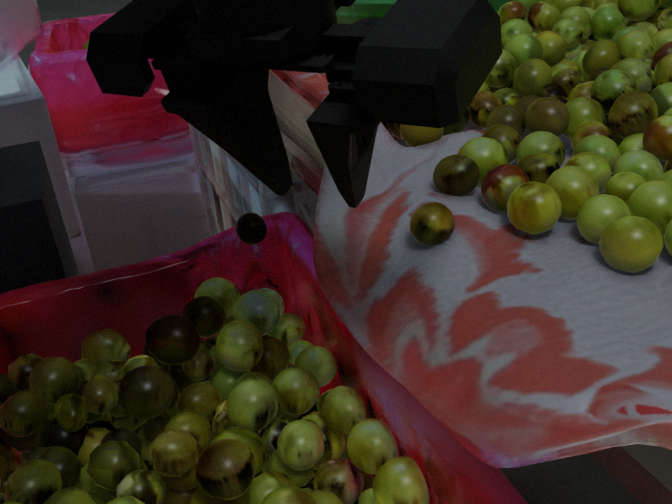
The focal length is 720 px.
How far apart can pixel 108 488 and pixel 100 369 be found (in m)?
0.102

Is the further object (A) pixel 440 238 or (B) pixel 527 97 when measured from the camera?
(B) pixel 527 97

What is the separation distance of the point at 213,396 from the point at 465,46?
0.955ft

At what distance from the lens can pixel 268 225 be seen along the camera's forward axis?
559mm

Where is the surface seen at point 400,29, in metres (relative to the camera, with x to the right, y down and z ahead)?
(0.025, -0.084, 0.272)

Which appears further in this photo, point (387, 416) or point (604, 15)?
point (604, 15)

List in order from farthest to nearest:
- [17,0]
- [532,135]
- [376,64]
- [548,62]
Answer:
[17,0]
[548,62]
[532,135]
[376,64]

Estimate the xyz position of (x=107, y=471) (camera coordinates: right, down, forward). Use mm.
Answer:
(-134, 129, 423)

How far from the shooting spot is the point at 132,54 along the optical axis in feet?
1.062

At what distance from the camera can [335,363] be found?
1.618 feet

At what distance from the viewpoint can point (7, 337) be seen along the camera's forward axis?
0.503 metres

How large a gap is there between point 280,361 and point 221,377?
0.138 ft

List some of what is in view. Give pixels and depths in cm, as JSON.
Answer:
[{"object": "round fruit", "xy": [434, 227], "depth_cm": 42.6}]

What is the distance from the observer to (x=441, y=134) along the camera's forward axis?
562 millimetres

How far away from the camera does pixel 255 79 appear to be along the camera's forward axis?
353 millimetres

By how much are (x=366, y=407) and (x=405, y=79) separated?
249 mm

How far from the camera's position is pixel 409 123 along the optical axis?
27.3 centimetres

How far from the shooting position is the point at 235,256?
0.553 m
